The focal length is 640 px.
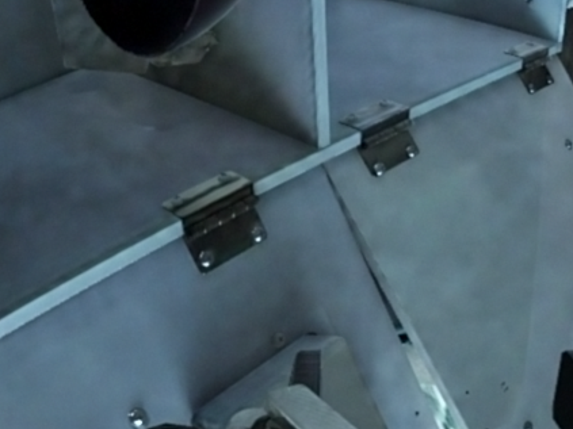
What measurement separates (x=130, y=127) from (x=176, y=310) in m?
0.150

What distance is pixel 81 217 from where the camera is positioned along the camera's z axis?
31.7 centimetres

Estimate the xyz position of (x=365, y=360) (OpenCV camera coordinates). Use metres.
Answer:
(0.045, 0.085, 0.363)

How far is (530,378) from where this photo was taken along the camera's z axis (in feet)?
1.320

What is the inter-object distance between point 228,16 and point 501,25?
29.8cm

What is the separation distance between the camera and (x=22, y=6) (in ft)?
1.526

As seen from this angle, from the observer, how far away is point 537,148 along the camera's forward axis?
0.472 m

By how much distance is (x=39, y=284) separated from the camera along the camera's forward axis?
27.2 cm

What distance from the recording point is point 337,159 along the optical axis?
375 mm

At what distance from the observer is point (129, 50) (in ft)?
1.113

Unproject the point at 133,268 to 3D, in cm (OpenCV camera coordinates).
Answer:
(-7.3, 2.5, 29.8)

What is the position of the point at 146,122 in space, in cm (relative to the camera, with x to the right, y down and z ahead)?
(-9.2, -6.1, 41.0)

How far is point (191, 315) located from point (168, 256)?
3.1 cm

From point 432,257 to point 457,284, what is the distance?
0.082 ft

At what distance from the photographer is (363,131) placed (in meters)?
0.375

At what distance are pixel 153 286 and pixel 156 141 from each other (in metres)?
0.114

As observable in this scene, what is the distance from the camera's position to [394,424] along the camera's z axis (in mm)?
369

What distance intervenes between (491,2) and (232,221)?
1.197 ft
